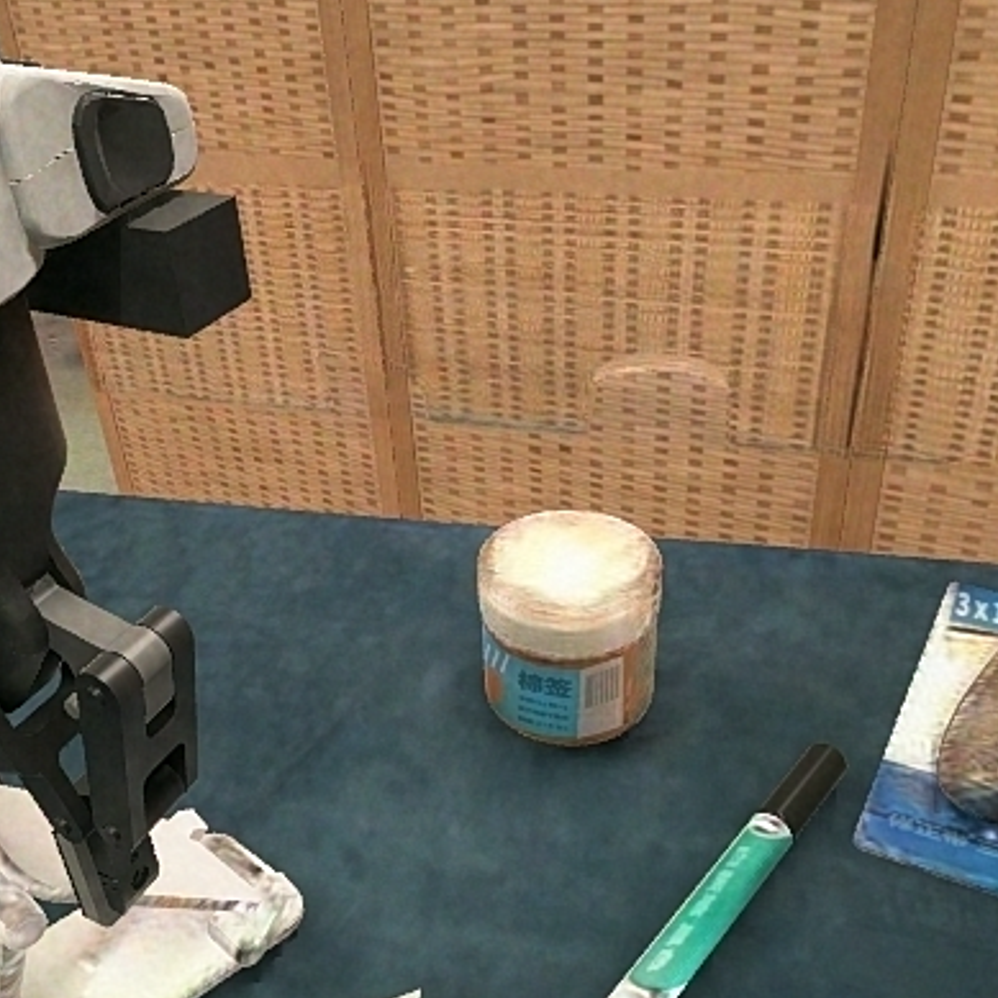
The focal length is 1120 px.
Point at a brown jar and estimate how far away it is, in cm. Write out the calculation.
Location: (599, 683)
Opposite edges: (485, 680), (653, 683)
Span in the image = √((653 - 485)² + (683 - 680)²) = 168 px
Real span ≈ 7.0 cm
Depth = focal length × real span / span in the image = 1120 × 7.0 / 168 = 46.7 cm
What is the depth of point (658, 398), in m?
1.092
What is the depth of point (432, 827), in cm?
43.2
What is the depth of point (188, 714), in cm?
25.6
